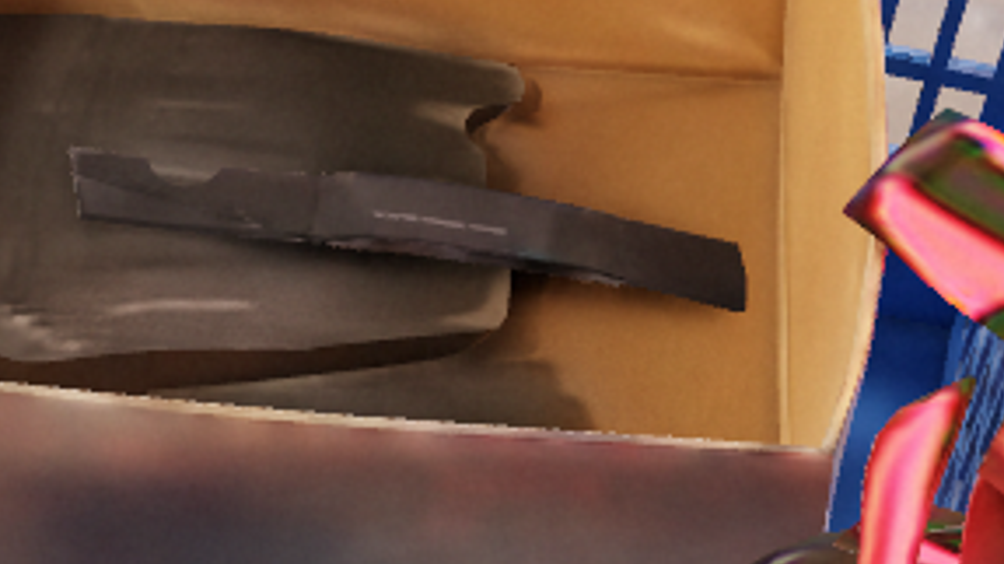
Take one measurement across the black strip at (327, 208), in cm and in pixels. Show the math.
Actual size ≈ 29.7 cm
Edge pixels: (73, 173), (744, 268)
Size in the image = √((744 - 73)² + (268 - 173)²) = 678 px
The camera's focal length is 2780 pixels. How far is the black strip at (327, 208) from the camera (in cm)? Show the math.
Distance from the camera = focal length × actual size / size in the image = 2780 × 29.7 / 678 = 121.8 cm
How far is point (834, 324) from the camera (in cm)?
105.9
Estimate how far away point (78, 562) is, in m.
1.080
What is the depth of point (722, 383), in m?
1.184
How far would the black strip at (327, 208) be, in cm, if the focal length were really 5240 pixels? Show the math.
Distance from the camera = focal length × actual size / size in the image = 5240 × 29.7 / 678 = 229.5 cm
